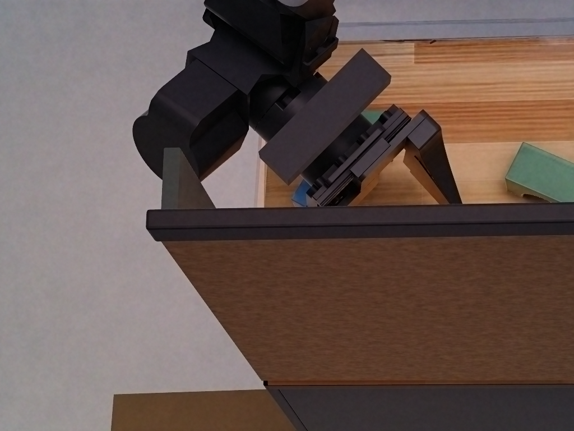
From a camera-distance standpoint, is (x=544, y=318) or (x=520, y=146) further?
(x=520, y=146)

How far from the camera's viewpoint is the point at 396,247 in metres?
1.107

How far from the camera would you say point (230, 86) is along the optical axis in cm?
129.9

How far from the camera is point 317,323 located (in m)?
1.273

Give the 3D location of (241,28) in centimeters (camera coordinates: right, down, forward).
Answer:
(-2.9, -11.7, 129.5)

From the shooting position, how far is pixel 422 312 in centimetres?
123.8

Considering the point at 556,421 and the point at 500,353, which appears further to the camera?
the point at 556,421

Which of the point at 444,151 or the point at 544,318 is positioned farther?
the point at 444,151

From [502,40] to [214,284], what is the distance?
0.386 metres

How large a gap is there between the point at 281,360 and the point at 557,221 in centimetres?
36.8

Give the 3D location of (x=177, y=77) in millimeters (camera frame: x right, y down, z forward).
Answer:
(-68, -86, 1298)

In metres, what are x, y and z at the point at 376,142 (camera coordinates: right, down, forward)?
(0.057, -0.046, 1.311)

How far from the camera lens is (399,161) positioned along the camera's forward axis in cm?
146.6

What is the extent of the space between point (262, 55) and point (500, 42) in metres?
0.237

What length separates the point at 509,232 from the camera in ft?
3.491

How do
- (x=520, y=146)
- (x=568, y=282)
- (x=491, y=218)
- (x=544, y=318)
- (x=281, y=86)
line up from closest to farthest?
(x=491, y=218) → (x=568, y=282) → (x=544, y=318) → (x=281, y=86) → (x=520, y=146)

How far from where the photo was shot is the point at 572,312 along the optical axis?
122.7cm

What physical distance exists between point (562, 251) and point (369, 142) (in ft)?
0.759

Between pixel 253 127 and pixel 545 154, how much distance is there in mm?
210

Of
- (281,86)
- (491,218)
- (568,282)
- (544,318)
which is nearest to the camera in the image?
(491,218)

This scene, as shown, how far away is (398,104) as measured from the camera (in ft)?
4.850

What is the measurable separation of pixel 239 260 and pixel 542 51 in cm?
41.8

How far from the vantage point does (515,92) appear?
146.8cm
